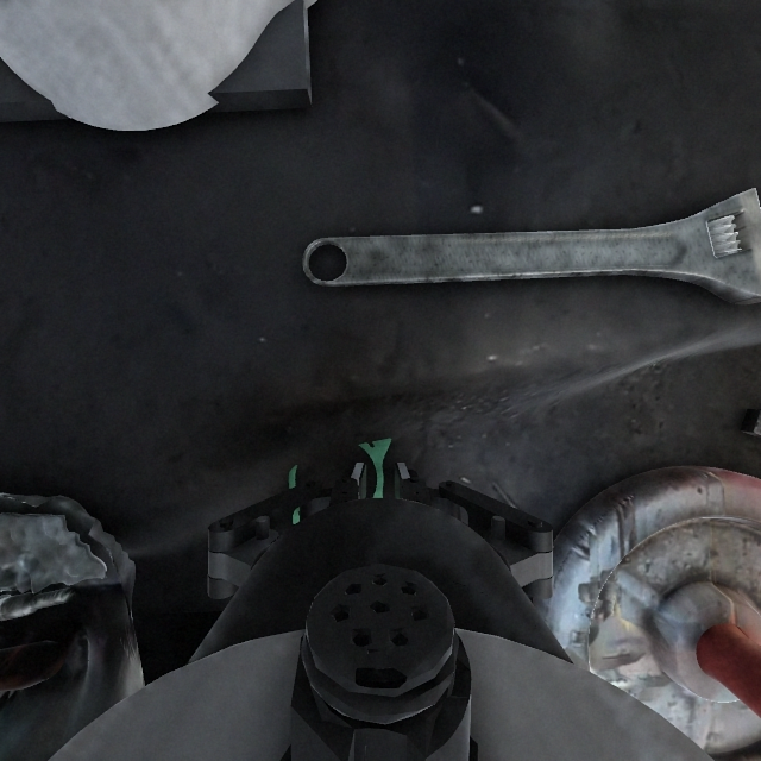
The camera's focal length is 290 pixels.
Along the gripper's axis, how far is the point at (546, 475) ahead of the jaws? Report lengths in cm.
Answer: 1.0 cm
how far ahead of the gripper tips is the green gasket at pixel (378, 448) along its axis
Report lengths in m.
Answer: 0.007 m
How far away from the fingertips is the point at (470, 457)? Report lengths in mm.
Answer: 66 mm
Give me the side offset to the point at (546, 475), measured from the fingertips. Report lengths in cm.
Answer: right: 11.7 cm
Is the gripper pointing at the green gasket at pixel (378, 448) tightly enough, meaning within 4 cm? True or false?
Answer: true
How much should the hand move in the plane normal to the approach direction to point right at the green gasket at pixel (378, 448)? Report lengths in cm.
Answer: left: 0.1 cm; up: 2.0 cm
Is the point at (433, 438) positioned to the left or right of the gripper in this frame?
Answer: right
